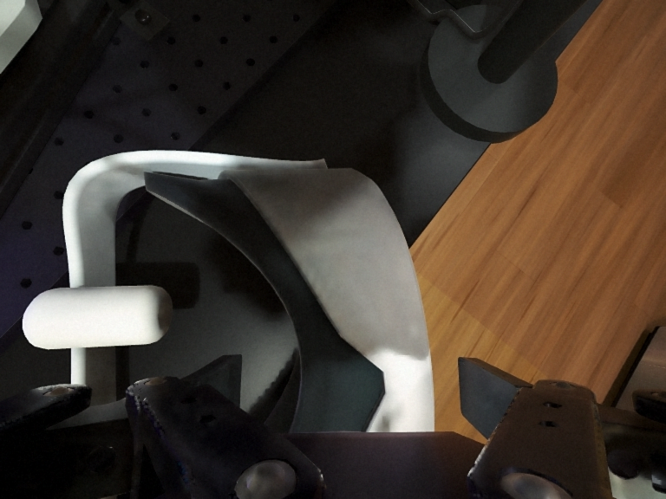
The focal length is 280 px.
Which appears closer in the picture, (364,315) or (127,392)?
(127,392)

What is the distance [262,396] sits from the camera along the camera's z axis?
190 mm

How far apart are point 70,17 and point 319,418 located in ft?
0.86

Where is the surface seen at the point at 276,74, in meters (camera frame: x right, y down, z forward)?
(-0.044, -0.135, 0.220)

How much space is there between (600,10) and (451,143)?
1.72 meters

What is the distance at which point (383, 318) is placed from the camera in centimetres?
11.8

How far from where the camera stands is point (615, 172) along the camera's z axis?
1121 mm

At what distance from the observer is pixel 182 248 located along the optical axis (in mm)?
196

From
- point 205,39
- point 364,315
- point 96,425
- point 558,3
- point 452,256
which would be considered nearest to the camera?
point 96,425

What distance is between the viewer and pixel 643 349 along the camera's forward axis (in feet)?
3.24

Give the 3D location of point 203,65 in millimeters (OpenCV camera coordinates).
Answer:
(-92, -131, 202)

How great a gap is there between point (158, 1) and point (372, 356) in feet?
0.91

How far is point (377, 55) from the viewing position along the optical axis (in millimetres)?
232

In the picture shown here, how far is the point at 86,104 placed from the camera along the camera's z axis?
19.0cm

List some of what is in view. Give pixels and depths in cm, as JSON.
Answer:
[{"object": "headset", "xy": [326, 274], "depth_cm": 11.6}]

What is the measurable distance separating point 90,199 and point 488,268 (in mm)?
1101

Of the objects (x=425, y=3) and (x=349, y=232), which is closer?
(x=349, y=232)

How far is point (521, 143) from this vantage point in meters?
1.09
